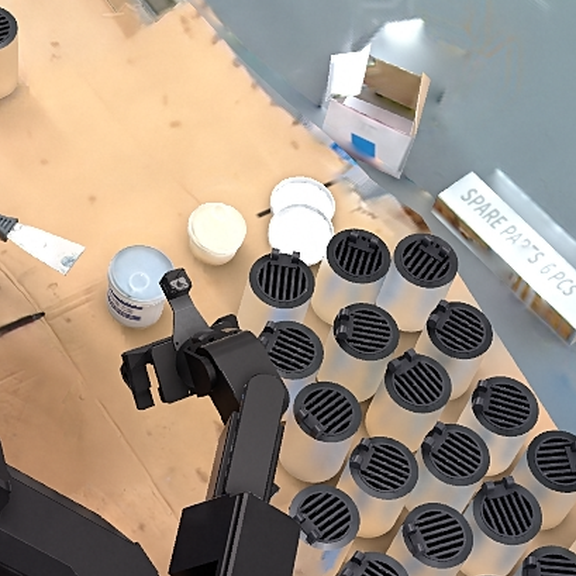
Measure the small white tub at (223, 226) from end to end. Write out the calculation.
Actual size ~ 8.2 cm
Opposite edges: (217, 203), (217, 264)
Apparent size = 264 - 203 = 61 px
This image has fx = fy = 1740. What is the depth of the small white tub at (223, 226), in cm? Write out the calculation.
Distance = focal length * actual size / apparent size = 1740 * 8.2 / 61 = 233.9 cm
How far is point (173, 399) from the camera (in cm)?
190.8
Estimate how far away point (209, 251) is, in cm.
226.8
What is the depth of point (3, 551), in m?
1.521
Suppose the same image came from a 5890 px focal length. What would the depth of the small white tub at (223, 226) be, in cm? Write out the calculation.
Distance = focal length * actual size / apparent size = 5890 * 8.2 / 61 = 791.8 cm
